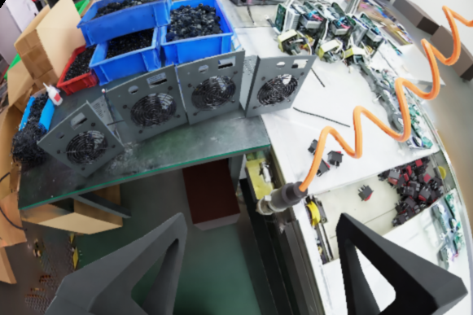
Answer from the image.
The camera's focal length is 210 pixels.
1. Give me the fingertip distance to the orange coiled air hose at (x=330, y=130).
18.3 cm
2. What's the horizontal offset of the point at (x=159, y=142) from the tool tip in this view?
20.6 cm to the left
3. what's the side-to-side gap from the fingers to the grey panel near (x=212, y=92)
8.9 cm to the left
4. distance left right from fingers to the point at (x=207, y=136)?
10.7 cm to the left
